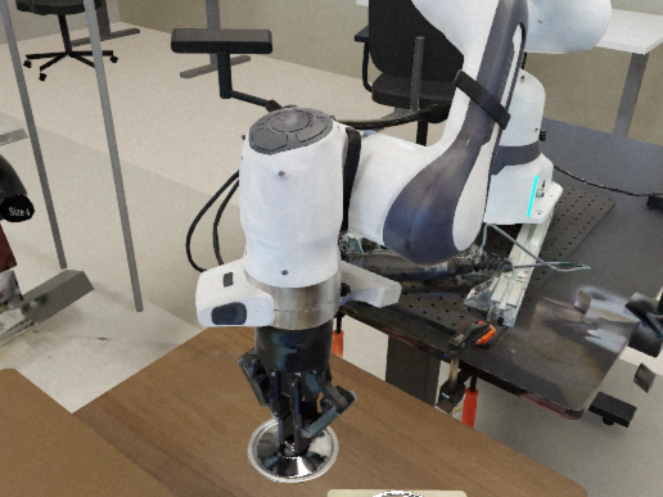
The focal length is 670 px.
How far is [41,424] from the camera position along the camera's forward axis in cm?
76.1

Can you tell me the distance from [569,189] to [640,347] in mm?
453

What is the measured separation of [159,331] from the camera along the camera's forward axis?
7.473ft

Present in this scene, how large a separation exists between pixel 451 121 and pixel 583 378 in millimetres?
524

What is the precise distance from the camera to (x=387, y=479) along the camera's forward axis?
858 millimetres

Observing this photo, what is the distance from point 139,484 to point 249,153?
38.0 centimetres

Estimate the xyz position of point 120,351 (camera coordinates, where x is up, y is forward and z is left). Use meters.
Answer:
(-0.334, 2.187, 0.686)

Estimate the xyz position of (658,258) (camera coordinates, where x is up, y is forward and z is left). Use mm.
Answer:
(-19, 1205, -593)

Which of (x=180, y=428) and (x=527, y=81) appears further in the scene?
(x=527, y=81)

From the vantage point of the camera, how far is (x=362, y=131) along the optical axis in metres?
0.606

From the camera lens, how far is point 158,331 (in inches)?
89.68

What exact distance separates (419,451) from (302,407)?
0.297 meters

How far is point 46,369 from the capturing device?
2.106 meters

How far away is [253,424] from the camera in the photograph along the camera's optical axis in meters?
0.939

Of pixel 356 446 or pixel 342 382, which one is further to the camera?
pixel 342 382

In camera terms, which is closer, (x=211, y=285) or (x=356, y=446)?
(x=211, y=285)

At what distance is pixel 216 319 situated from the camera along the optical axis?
0.587 metres
